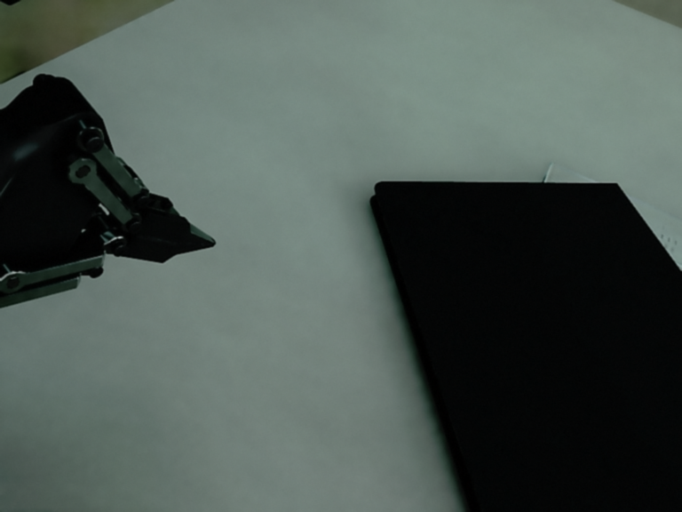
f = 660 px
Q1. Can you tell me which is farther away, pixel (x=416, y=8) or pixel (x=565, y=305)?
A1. pixel (x=416, y=8)

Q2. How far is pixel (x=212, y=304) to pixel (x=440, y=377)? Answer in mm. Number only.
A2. 158

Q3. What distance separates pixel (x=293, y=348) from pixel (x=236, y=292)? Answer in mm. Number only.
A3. 60

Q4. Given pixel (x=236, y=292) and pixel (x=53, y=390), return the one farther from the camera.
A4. pixel (x=236, y=292)

